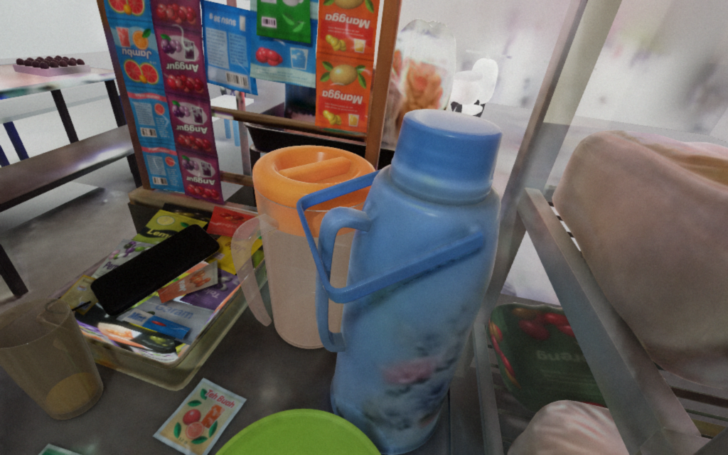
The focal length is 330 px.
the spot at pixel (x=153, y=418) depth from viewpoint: 382 millimeters.
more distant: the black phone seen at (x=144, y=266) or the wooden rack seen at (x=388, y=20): The black phone.
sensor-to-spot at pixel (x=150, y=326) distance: 412 millimeters.
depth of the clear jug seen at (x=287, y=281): 406 millimeters.
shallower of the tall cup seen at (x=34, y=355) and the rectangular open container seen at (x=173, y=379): The tall cup.
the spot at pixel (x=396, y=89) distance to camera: 644 millimeters.
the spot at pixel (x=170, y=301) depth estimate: 458 millimeters.
